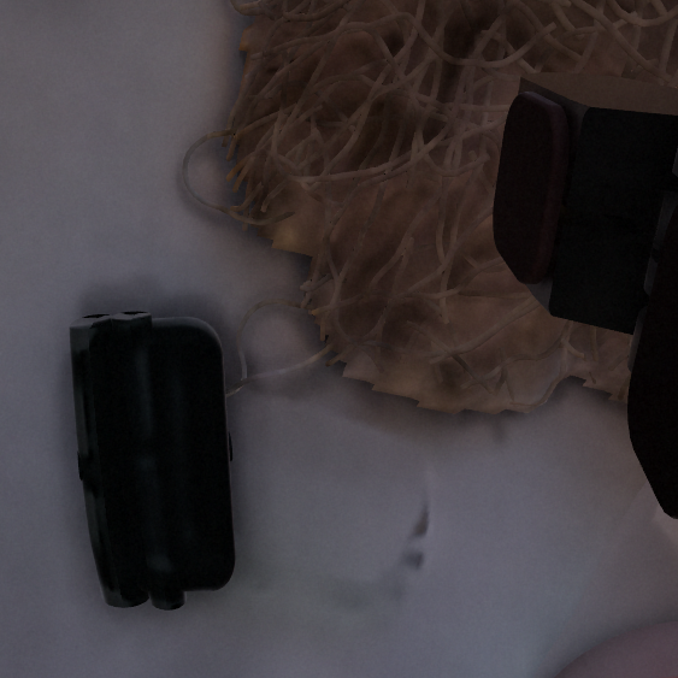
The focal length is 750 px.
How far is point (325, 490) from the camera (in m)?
0.293
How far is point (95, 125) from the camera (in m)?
0.254
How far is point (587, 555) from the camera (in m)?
0.305
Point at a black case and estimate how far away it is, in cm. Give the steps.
Position in the image: (166, 434)
Edges: (78, 466), (232, 454)
Apparent size = √((232 − 78)² + (466 − 454)²) = 154 px
Real size ≈ 5.4 cm
Distance = focal length × real size ÷ apparent size = 750 × 5.4 ÷ 154 = 26.3 cm
